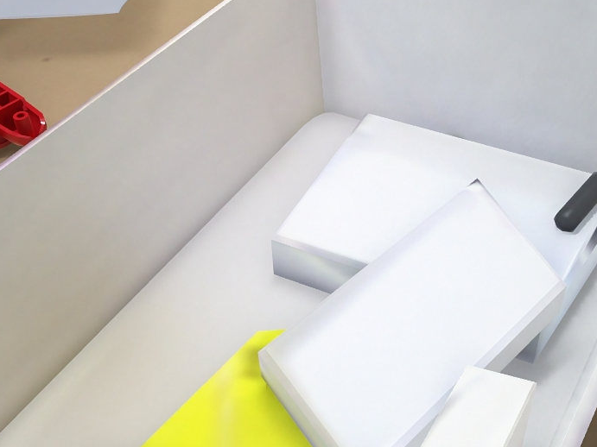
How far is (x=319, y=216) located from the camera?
1.057 ft

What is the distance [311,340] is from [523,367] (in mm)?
76

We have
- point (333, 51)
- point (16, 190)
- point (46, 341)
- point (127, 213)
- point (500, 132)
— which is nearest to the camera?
point (16, 190)

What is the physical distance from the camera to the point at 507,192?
1.076ft

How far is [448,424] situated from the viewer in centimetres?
22.6

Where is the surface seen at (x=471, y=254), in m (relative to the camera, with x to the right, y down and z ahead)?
(0.056, 0.010, 0.282)

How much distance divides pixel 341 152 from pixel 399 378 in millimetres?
119

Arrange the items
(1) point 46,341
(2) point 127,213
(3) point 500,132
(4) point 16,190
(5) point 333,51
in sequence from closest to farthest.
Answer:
(4) point 16,190 → (1) point 46,341 → (2) point 127,213 → (3) point 500,132 → (5) point 333,51

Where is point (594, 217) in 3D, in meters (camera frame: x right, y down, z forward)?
(0.109, -0.002, 0.316)

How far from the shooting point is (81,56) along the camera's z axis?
459 mm

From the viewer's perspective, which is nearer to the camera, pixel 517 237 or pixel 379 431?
pixel 379 431

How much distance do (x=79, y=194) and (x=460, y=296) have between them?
0.428 feet

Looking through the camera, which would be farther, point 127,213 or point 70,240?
point 127,213

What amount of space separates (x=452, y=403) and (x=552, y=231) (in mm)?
105

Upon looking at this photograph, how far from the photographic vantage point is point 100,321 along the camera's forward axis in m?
0.311

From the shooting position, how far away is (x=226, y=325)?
311 mm

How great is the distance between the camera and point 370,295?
27.8 cm

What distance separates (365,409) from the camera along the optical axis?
254 mm

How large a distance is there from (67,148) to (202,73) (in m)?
0.071

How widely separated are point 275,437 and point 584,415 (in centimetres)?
13.3

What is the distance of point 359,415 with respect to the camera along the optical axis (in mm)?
253

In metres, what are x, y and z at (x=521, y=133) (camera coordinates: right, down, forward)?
(0.094, -0.038, 0.362)

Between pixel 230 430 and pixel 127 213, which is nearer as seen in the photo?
pixel 230 430
